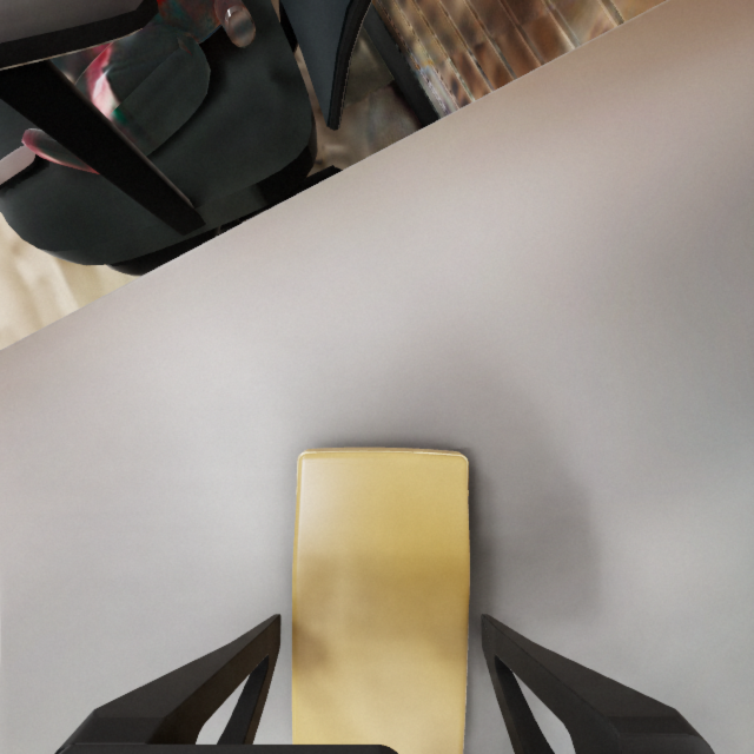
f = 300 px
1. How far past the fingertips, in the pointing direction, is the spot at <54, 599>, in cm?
Approx. 1.5 cm
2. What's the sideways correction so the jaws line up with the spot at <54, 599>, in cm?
16.0 cm to the left
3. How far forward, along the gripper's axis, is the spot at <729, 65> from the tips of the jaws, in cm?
Approx. 1.7 cm
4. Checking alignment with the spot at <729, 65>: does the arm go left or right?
Right
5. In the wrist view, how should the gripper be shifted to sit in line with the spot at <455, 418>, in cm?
3.8 cm to the right, 9.1 cm up
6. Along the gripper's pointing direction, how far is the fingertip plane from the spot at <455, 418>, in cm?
Approx. 1.6 cm
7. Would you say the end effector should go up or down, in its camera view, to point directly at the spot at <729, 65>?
Up
